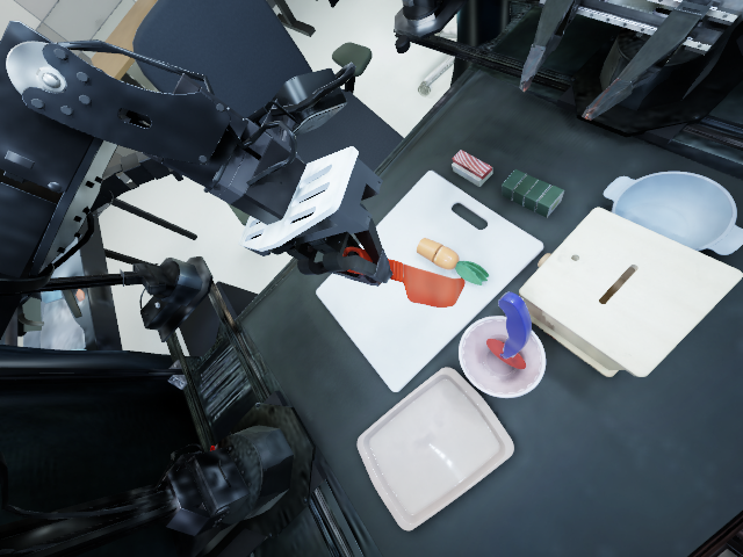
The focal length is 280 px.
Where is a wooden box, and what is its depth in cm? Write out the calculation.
Position in the image: (628, 289)
Endpoints: (577, 355), (664, 236)
Size in pixels = √((664 − 577)² + (355 − 236)²) = 147 px
Physical size ≈ 18.4 cm
Distance from the camera = focal length × physical size ÷ size in pixels = 280 × 18.4 ÷ 147 = 35.0 cm
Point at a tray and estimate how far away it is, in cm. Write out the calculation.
Position in the image: (418, 451)
Endpoints: (375, 488), (487, 404)
Size in pixels = √((487 − 375)² + (488 − 404)²) = 140 px
Physical size ≈ 22.7 cm
Distance from the camera = focal length × physical size ÷ size in pixels = 280 × 22.7 ÷ 140 = 45.4 cm
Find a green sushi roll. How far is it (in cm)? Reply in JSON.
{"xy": [532, 203], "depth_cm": 47.9}
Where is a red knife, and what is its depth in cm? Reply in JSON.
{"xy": [416, 288], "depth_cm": 30.4}
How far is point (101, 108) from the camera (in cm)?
12.5
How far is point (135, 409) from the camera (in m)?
0.60
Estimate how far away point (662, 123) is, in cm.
43.3
